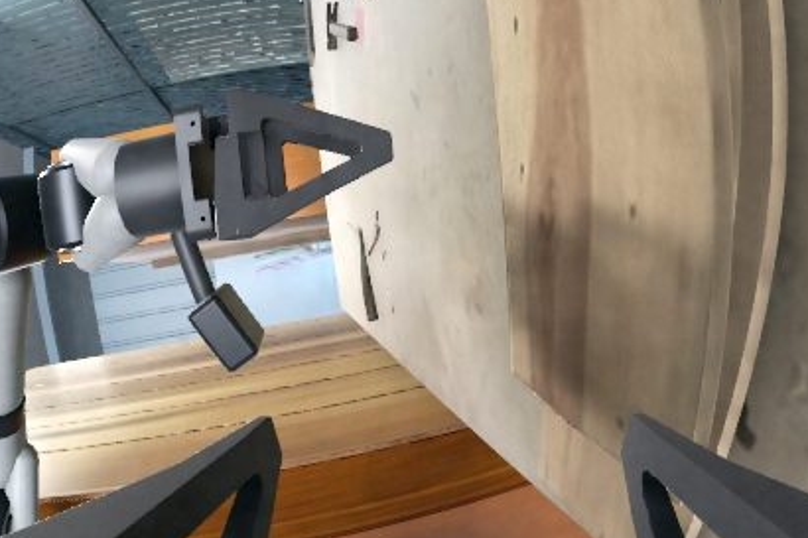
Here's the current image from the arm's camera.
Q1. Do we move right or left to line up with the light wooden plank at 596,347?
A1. right

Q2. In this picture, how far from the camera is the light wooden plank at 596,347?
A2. approx. 0.206 m

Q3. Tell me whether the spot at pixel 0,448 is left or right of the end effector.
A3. left

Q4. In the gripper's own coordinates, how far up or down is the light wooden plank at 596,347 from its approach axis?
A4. down 0.029 m

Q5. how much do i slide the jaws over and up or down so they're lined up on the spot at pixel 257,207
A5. left 0.083 m, up 0.030 m

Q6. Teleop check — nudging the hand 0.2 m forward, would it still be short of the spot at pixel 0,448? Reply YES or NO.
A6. NO

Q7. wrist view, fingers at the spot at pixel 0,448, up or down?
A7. down

